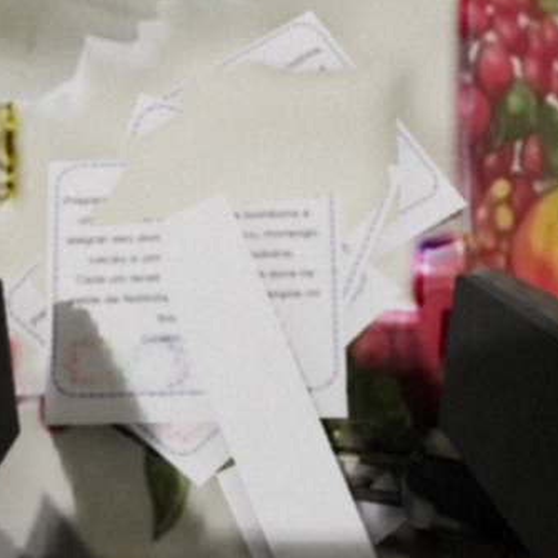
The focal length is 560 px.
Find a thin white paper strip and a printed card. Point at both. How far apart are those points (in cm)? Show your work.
Thin white paper strip: pixel (307, 483), depth ~ 11.0 cm
Printed card: pixel (109, 277), depth ~ 11.6 cm
Gap in the image plane ~ 5.8 cm
Depth gap = 11.6 - 11.0 = 0.6 cm
Distance = sqrt(gap in the image plane**2 + depth gap**2) = sqrt(5.8**2 + 0.6**2) = 5.8 cm
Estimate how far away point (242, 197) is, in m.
0.12
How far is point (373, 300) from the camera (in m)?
0.12
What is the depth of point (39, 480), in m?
0.12
